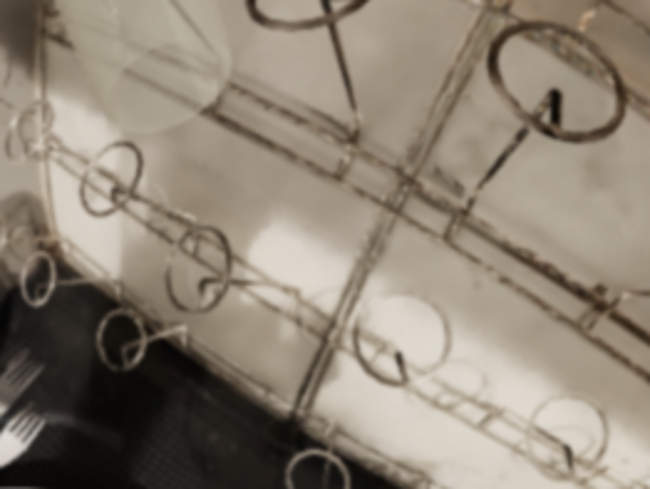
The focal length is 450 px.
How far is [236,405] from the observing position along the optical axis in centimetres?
37.0

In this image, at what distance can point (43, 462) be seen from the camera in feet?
0.923

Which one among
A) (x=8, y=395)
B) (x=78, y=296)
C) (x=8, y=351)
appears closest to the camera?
(x=8, y=395)

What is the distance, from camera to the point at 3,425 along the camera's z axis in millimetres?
292

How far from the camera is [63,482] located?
275 mm

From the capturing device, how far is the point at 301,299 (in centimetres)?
28.0

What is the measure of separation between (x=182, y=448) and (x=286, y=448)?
89 mm

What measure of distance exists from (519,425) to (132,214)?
31.5cm

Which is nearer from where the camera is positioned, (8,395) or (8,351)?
(8,395)

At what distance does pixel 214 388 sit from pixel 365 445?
0.473ft

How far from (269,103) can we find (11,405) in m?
0.321

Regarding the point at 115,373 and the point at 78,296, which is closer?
the point at 115,373

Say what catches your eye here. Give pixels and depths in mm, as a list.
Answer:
- wire rack [614, 75]: 95 mm
- fork [11, 450]: 277 mm

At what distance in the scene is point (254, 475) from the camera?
1.059 feet

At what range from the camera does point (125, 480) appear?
0.959 feet

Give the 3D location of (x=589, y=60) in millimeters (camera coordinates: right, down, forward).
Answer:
(96, -76, 142)

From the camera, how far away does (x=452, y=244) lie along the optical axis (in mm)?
210

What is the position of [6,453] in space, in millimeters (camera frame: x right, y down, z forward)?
(-270, 146, 273)
